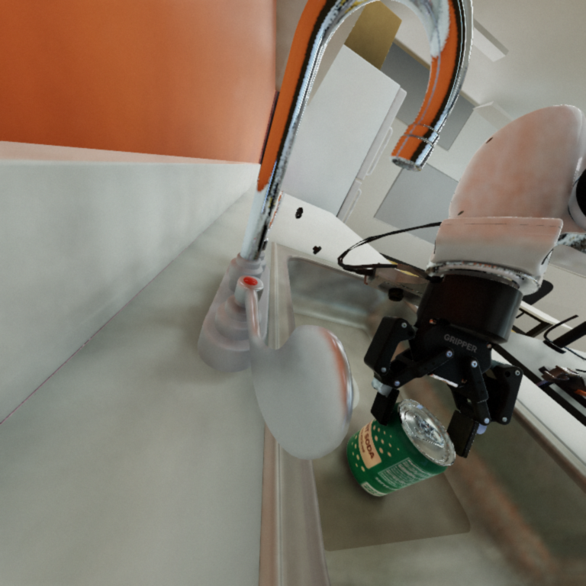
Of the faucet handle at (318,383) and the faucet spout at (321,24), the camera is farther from the faucet spout.
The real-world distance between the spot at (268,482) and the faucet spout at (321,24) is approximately 9.5 inches.
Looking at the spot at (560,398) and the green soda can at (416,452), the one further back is the spot at (560,398).
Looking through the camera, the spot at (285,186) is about 54.5 inches away.
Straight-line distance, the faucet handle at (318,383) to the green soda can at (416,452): 7.7 inches.
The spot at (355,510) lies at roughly 7.4 inches from the camera.
